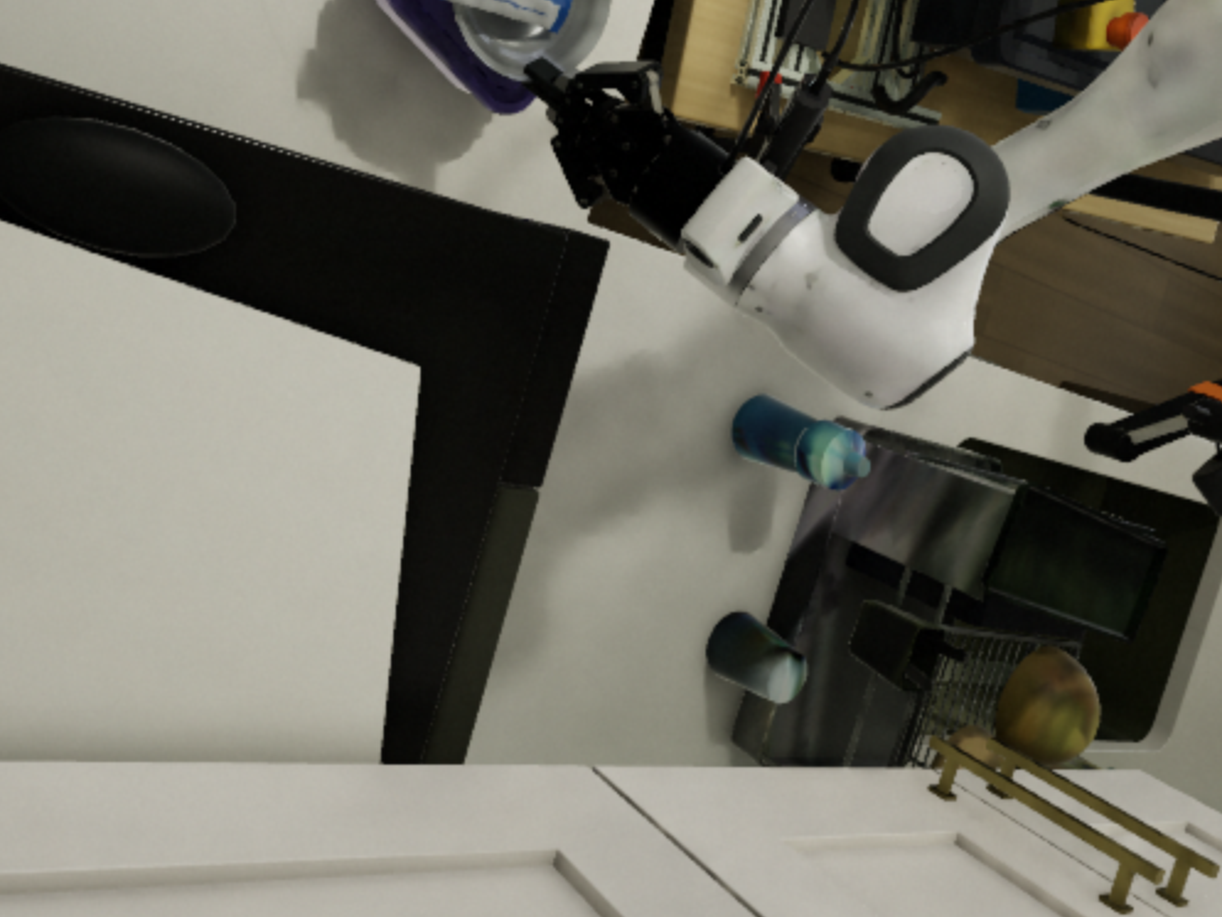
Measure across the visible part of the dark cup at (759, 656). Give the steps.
Real span: about 10.6 cm
Edges: (711, 633), (806, 680)
Span in the image = sqrt((806 - 711)^2 + (680 - 633)^2) = 106 px
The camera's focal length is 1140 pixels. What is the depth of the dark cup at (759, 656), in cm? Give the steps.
Depth = focal length * real span / span in the image = 1140 * 10.6 / 106 = 114.0 cm
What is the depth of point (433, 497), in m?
0.62
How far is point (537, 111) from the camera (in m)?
0.99
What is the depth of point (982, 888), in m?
0.68
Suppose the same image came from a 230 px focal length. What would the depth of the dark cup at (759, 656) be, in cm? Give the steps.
Depth = focal length * real span / span in the image = 230 * 10.6 / 106 = 23.0 cm
